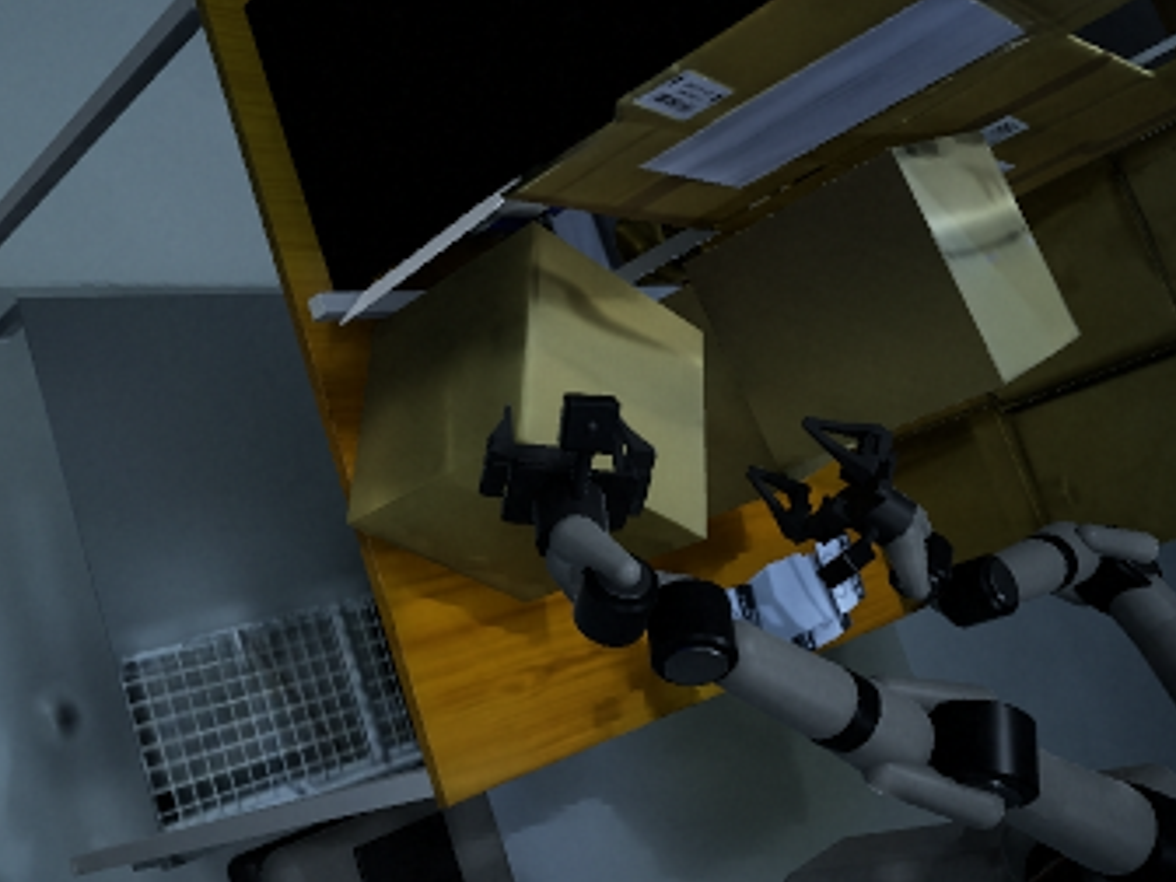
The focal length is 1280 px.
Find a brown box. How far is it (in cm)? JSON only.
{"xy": [943, 246], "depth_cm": 121.9}
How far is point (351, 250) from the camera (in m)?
1.377
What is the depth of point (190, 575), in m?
2.093
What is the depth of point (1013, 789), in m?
0.986
